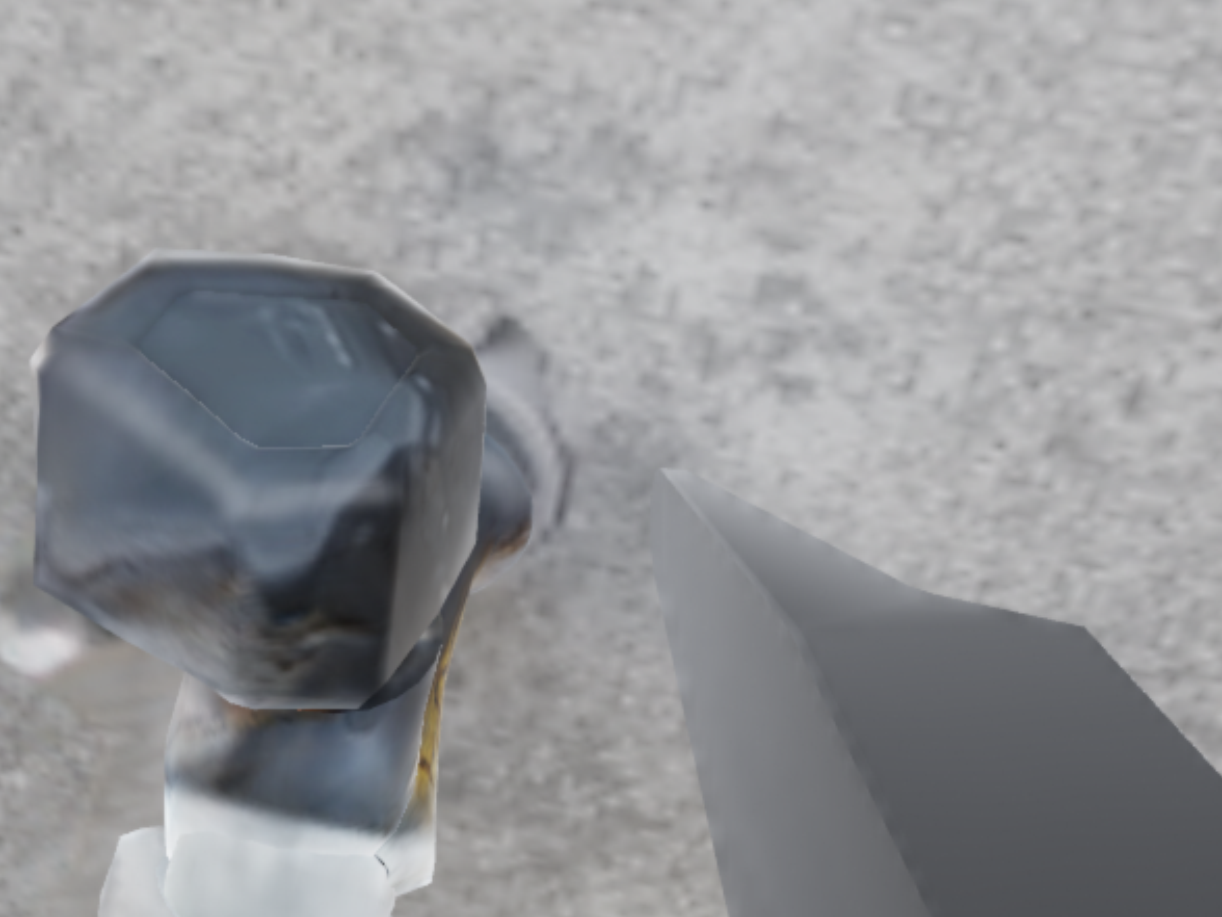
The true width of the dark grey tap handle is 3.1 centimeters.
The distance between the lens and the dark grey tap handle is 7.4 centimeters.
